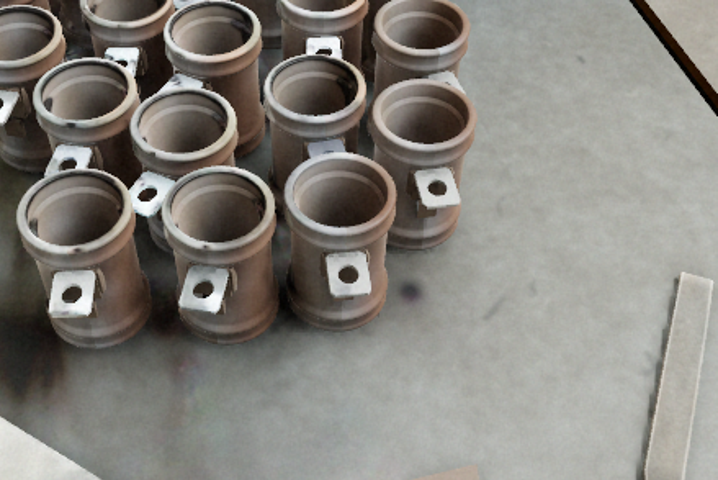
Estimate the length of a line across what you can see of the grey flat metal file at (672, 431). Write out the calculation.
Actual size ~ 2.1 cm
Opposite edges: (649, 427), (691, 435)
Apparent size = sqrt((691 - 649)**2 + (435 - 427)**2) = 43 px
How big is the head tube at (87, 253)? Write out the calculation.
Actual size ~ 9.9 cm
Opposite edges: (60, 171), (118, 343)
Apparent size = sqrt((118 - 60)**2 + (343 - 171)**2) = 182 px
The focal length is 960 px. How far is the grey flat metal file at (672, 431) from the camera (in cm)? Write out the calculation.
Distance from the camera = focal length * actual size / apparent size = 960 * 2.1 / 43 = 46.9 cm
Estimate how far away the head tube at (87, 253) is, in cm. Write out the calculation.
Distance from the camera = focal length * actual size / apparent size = 960 * 9.9 / 182 = 52.2 cm
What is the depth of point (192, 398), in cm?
51.0
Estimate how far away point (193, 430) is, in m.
0.499
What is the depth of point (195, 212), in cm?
50.6
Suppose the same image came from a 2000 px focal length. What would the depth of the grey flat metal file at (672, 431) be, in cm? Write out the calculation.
Distance from the camera = focal length * actual size / apparent size = 2000 * 2.1 / 43 = 97.7 cm
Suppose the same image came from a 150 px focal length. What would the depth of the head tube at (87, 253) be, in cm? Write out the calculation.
Distance from the camera = focal length * actual size / apparent size = 150 * 9.9 / 182 = 8.2 cm
